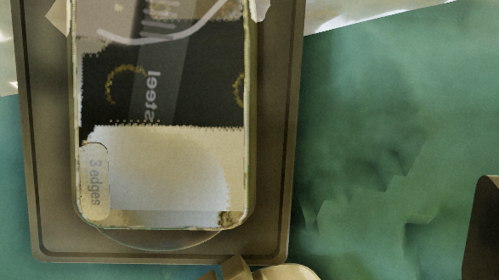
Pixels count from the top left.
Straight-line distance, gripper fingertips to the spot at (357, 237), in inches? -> 2.5 inches
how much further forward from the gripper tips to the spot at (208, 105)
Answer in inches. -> 0.9 inches
